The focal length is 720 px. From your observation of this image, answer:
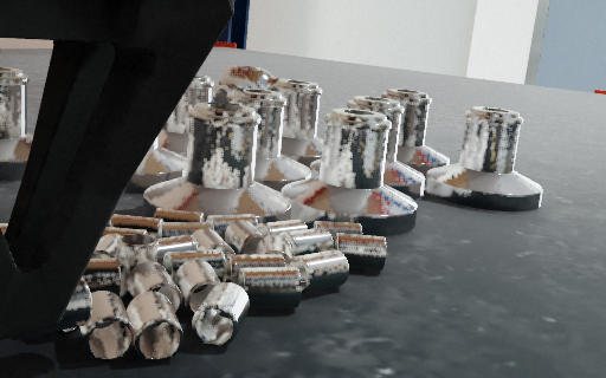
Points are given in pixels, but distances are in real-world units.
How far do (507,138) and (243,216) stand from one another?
0.501ft

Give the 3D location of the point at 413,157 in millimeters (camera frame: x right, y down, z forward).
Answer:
(59, -17, 383)

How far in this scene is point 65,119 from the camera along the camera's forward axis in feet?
0.50

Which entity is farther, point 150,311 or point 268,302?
point 268,302

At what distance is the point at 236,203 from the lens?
10.09 inches

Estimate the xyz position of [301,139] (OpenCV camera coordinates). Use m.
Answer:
(-0.001, -0.026, 0.381)

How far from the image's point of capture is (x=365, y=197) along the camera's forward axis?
0.28m

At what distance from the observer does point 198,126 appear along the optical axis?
259mm

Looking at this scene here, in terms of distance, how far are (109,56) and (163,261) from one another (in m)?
0.07

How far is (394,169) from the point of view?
336 millimetres

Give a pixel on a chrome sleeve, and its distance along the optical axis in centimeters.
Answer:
[361, 255], 23.1 centimeters

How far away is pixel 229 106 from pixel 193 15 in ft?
0.47

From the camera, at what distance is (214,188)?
0.856 ft

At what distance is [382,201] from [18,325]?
0.17 m

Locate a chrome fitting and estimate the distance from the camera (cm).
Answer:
[478,182], 33.4 cm

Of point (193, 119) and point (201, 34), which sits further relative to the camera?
point (193, 119)

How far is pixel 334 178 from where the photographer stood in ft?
0.93

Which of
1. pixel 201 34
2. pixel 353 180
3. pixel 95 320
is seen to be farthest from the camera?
pixel 353 180

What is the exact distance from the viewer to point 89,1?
12.4cm
